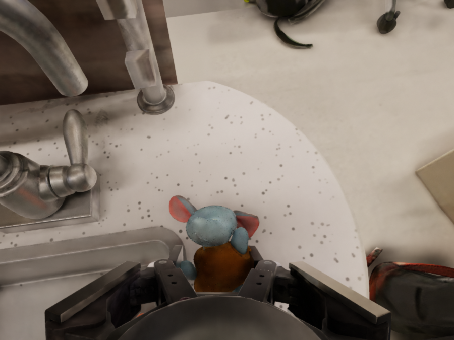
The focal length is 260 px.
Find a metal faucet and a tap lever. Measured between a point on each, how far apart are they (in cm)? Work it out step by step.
Metal faucet: at (25, 15), depth ≈ 11.6 cm
Tap lever: at (84, 175), depth ≈ 21.5 cm
Offset across the image ≈ 6.9 cm
Depth offset = 21.5 - 11.6 = 9.9 cm
Distance = sqrt(offset across the image^2 + depth offset^2) = sqrt(6.9^2 + 9.9^2) = 12.1 cm
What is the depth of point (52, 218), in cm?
23.6
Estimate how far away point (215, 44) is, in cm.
112.4
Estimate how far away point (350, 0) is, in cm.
121.7
